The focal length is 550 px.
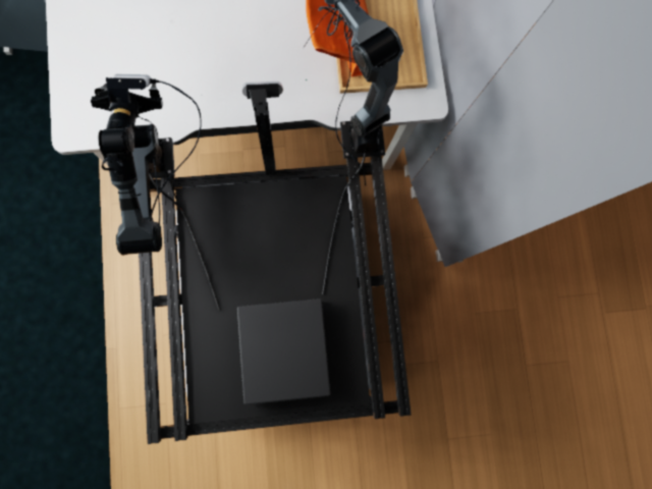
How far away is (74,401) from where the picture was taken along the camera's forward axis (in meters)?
2.216

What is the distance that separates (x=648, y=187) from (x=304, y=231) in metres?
1.788

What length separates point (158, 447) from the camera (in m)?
2.213

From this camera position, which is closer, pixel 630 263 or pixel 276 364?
pixel 276 364

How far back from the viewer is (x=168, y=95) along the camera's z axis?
5.443ft

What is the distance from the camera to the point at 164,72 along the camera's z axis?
5.476ft

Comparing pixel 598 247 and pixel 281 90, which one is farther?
pixel 598 247

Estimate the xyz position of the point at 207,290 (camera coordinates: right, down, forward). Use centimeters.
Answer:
(-33.6, 13.1, 155.9)

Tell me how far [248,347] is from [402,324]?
102.2cm

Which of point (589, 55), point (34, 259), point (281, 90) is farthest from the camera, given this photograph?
point (34, 259)

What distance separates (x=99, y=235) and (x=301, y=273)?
1160 mm

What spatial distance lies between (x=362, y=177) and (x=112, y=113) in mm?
1340

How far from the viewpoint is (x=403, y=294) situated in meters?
2.361

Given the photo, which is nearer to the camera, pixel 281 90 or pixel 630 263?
pixel 281 90

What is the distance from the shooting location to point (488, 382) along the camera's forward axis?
2.324 metres

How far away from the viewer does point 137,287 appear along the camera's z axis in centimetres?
230.4

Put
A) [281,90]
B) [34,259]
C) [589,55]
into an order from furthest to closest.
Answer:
1. [34,259]
2. [281,90]
3. [589,55]

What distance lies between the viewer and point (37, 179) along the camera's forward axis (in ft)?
7.691

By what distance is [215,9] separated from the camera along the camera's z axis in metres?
1.709

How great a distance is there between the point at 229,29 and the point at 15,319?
1.480m

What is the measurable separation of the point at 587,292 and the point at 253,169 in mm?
1561

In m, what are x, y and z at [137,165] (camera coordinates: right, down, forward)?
(-0.481, -0.201, 1.401)

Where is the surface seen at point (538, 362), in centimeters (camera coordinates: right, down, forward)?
(90.9, 50.3, 234.8)
